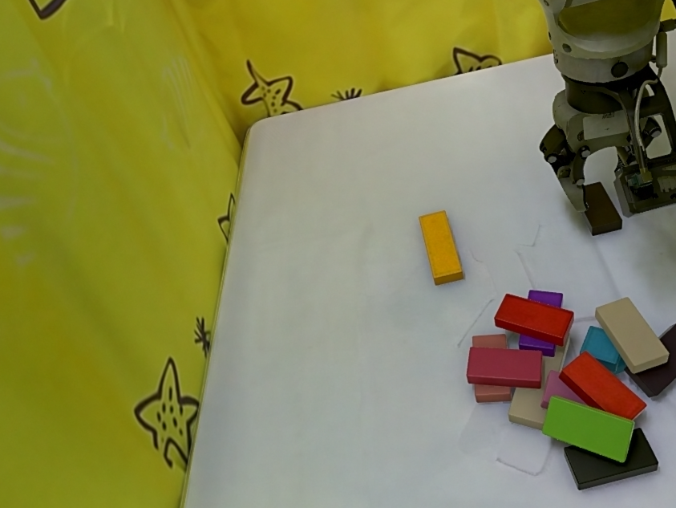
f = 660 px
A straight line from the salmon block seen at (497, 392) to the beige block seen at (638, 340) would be 0.118 metres long.
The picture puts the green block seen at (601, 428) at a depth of 0.476 metres.
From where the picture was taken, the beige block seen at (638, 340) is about 0.509 metres away.
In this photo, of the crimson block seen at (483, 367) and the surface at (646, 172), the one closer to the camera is the surface at (646, 172).
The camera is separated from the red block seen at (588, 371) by 0.510 metres.
